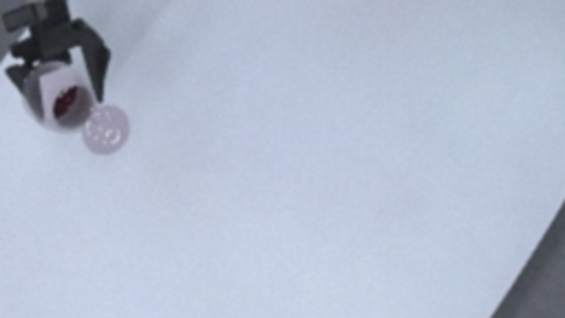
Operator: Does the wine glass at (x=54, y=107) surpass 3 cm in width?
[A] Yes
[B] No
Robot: A
